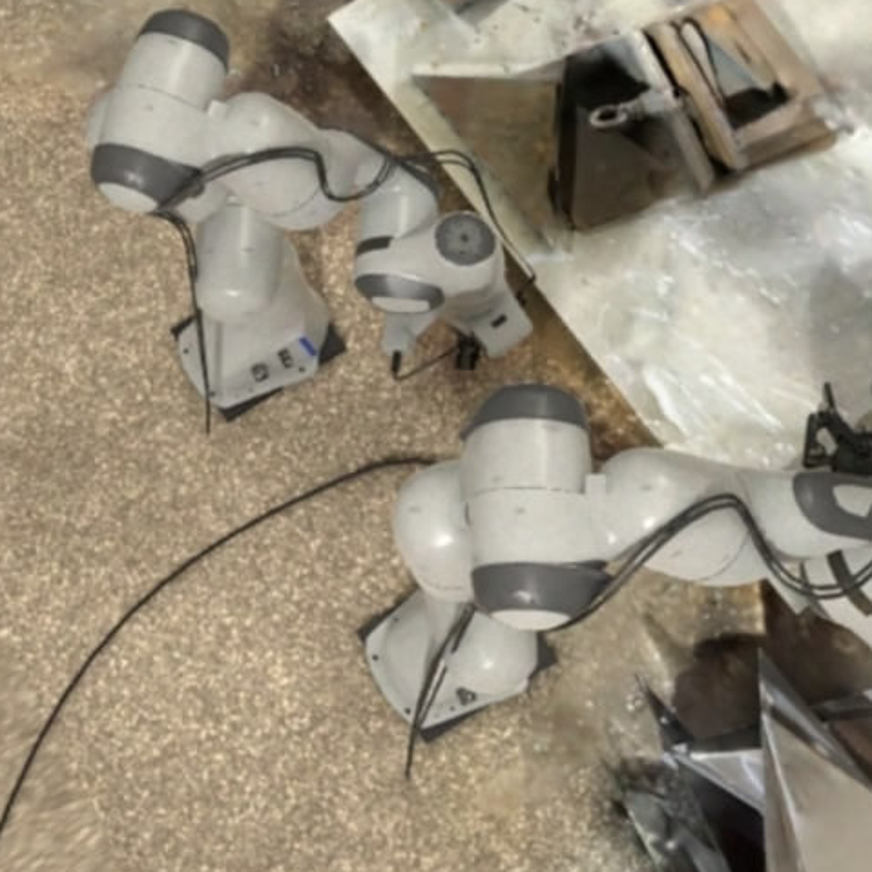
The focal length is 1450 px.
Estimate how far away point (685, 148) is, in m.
2.051
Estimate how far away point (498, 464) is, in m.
1.264
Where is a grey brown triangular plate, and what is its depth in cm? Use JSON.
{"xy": [511, 128], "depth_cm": 215.2}
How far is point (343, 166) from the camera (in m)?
1.565
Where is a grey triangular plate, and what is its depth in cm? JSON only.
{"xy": [851, 843], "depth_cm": 154.4}
